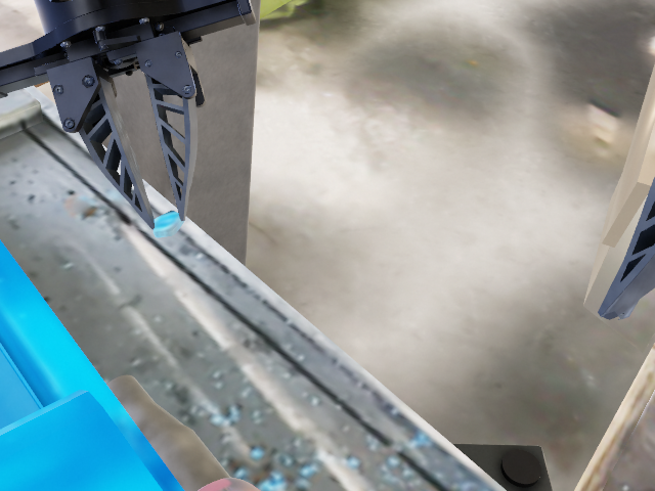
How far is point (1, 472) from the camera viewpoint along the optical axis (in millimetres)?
215

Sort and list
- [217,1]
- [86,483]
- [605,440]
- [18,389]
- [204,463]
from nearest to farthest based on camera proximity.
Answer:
[86,483] < [18,389] < [204,463] < [217,1] < [605,440]

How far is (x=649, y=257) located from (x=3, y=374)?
0.202 m

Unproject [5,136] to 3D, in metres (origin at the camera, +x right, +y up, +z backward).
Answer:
(-0.230, 0.078, -0.639)

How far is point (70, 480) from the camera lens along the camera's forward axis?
215mm

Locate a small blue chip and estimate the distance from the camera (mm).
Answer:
(164,229), 453 mm

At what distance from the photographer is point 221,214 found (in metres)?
0.863

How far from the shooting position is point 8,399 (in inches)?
11.92

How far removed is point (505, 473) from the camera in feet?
4.133

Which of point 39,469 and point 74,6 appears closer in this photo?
point 39,469

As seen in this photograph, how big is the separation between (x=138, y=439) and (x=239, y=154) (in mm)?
591

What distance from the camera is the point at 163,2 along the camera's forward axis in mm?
437

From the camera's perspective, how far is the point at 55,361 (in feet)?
0.899

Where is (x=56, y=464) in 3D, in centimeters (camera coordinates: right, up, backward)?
(-6.6, -5.3, -21.8)

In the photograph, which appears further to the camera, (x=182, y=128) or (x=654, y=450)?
(x=654, y=450)

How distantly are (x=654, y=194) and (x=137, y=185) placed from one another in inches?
11.33

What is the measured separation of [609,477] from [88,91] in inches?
25.58

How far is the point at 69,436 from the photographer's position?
0.224 metres
